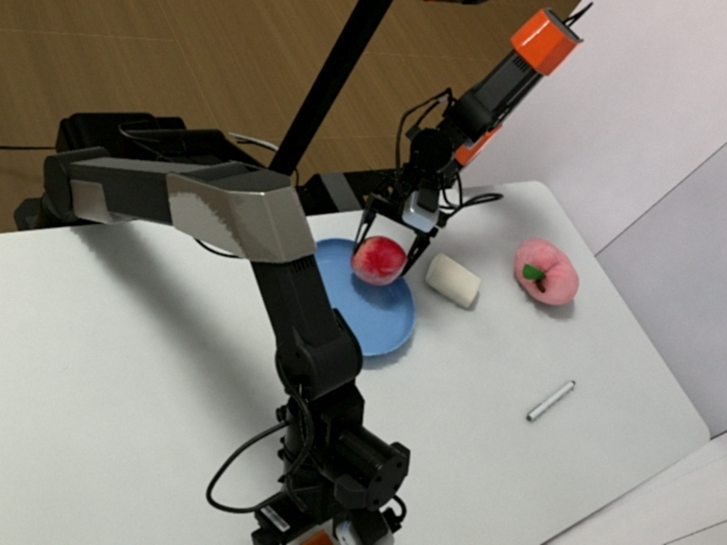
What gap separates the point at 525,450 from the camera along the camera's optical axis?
3.379 feet

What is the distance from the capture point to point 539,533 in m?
0.958

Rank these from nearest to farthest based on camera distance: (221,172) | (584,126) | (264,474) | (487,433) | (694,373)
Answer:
(221,172) < (264,474) < (487,433) < (694,373) < (584,126)

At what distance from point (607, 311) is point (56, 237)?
946mm

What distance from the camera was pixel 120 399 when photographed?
0.810m

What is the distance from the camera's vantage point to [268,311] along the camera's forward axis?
0.641 m

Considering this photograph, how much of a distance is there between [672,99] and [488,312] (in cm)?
50.2

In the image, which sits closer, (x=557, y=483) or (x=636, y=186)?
(x=557, y=483)

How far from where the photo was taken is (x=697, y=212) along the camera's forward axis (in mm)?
1208

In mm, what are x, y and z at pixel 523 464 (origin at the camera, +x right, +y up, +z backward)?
(232, -279, -1014)

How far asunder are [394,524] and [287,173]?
2.087ft

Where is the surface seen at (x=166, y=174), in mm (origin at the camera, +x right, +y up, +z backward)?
(-195, 97, -702)

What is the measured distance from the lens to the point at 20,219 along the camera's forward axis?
3.243ft

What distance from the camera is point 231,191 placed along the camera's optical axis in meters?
0.612

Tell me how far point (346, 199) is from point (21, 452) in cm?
72.9

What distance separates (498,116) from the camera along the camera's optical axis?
963mm

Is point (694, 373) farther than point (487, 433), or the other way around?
point (694, 373)
